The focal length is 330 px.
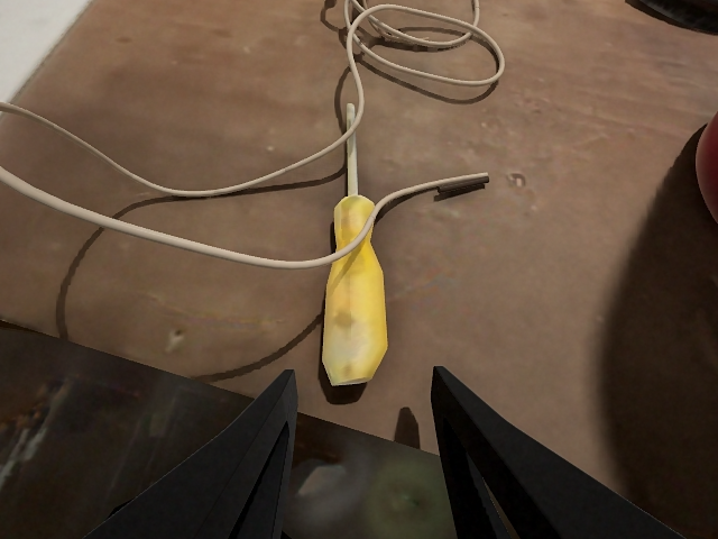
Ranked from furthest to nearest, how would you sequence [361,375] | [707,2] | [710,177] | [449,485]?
[707,2] → [710,177] → [361,375] → [449,485]

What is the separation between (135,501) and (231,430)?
2.0 centimetres

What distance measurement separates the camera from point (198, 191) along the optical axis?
153mm

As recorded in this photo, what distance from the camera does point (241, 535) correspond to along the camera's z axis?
0.08 m

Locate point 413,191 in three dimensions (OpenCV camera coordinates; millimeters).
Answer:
(25, -35, 152)

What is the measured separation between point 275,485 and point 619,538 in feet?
0.23

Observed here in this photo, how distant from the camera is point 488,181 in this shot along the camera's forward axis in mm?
153

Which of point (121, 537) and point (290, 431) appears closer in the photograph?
point (121, 537)

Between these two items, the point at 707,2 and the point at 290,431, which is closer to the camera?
the point at 290,431

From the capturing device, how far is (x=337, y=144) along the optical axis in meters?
0.14

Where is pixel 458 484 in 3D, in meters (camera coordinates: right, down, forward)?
(0.025, 0.054, 0.084)

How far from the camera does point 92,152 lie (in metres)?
0.12

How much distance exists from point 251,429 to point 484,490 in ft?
0.20

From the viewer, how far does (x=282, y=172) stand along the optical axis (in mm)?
149

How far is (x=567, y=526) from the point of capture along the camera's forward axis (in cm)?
4.4

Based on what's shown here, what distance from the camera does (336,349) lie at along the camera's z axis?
11.3cm

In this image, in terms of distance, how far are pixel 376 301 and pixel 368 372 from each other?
0.078 ft
